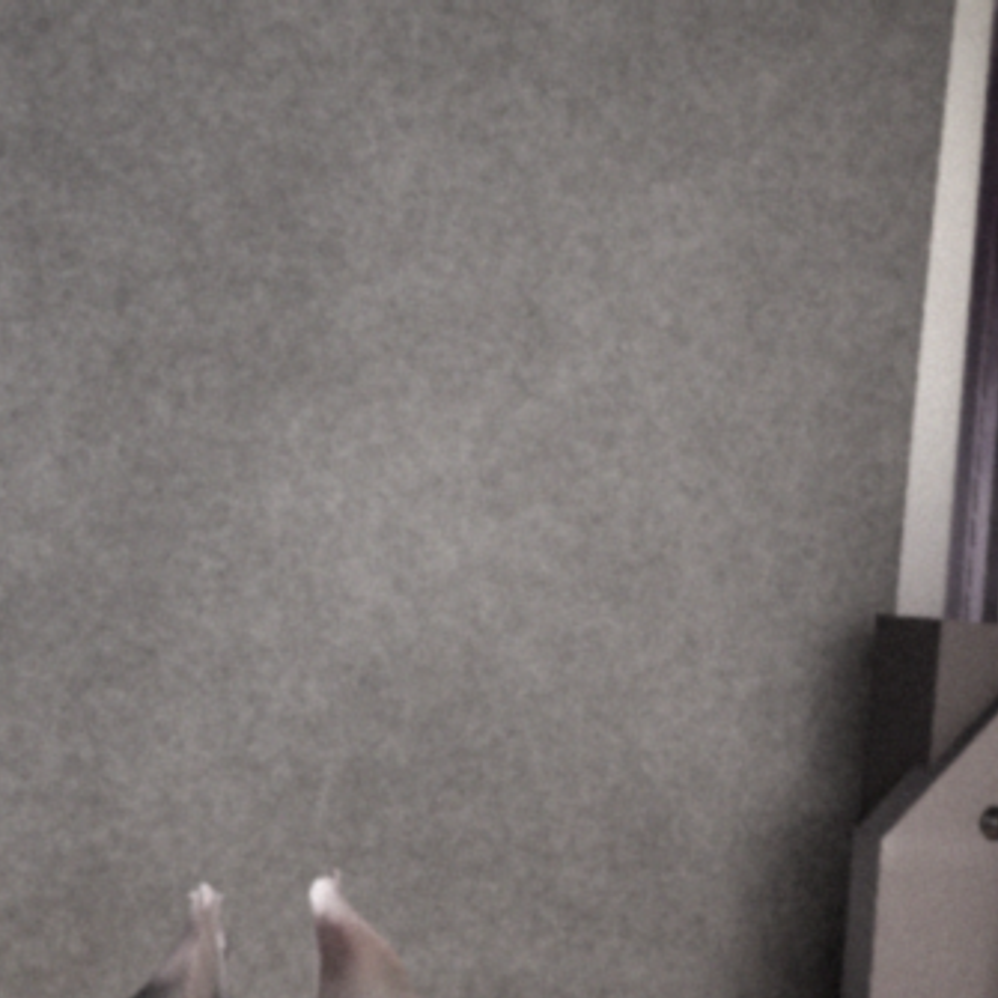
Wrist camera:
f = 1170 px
Can you tell me the distance from the gripper's fingers to the point at x=394, y=674?
Approximately 14.5 cm
Which direction and how far sideways to align the fingertips with the point at x=183, y=451?
3.4 cm to the left
Looking down the gripper's axis, how far ahead of the tips is the point at x=183, y=451?
Approximately 14.3 cm
